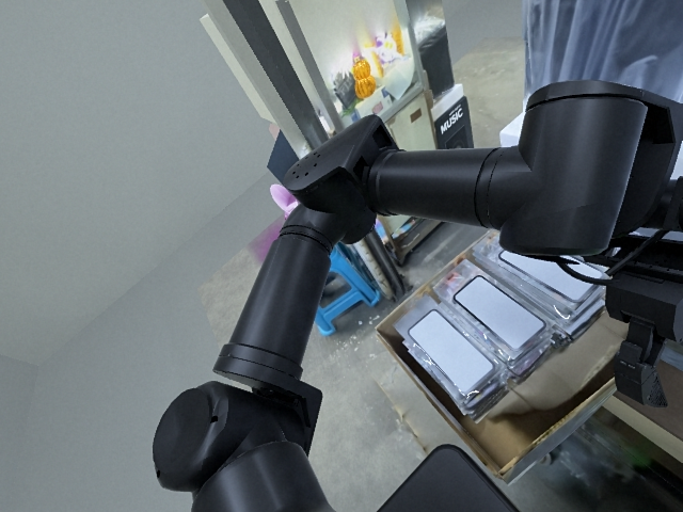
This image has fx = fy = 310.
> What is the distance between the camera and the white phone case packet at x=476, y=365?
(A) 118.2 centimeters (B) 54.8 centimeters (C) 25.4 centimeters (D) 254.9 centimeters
(B) 54.8 centimeters
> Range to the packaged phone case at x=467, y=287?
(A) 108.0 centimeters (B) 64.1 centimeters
(B) 64.1 centimeters
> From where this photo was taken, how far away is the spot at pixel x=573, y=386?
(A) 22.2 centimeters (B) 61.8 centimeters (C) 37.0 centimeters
(B) 61.8 centimeters
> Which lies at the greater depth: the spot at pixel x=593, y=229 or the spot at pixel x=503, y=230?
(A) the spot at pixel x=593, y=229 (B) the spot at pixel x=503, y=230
(B) the spot at pixel x=503, y=230
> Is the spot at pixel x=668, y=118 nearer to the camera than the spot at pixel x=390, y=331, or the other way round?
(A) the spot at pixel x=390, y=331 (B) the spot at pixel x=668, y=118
(B) the spot at pixel x=668, y=118
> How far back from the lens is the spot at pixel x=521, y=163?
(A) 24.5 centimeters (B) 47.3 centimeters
(A) 24.5 centimeters
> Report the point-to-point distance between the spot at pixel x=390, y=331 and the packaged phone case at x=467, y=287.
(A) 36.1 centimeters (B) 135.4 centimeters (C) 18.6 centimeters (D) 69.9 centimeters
(C) 18.6 centimeters
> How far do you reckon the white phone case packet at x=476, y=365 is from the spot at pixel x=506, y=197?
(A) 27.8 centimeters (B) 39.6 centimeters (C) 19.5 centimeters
(B) 39.6 centimeters
